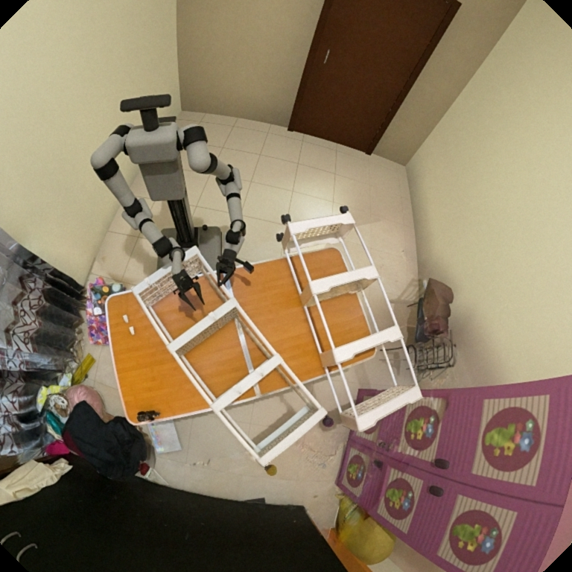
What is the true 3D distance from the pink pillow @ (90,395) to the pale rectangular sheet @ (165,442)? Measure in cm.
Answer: About 60.8cm.
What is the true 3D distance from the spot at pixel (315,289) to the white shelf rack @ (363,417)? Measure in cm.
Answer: About 54.5cm.
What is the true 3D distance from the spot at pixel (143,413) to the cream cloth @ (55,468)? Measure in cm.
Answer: About 92.0cm.
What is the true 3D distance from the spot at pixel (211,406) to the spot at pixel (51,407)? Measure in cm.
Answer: About 152.7cm.
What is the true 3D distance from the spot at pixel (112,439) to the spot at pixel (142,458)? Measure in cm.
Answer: About 22.7cm.
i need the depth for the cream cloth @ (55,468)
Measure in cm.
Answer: About 84.8cm.
